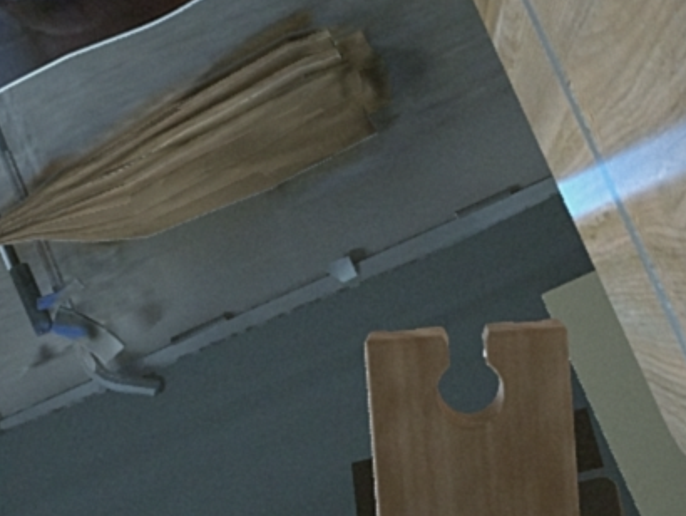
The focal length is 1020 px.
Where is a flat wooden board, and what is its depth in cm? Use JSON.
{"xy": [430, 468], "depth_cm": 19.5}
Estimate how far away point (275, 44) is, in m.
2.056
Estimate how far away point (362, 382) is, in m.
2.040
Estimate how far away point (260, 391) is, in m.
2.044
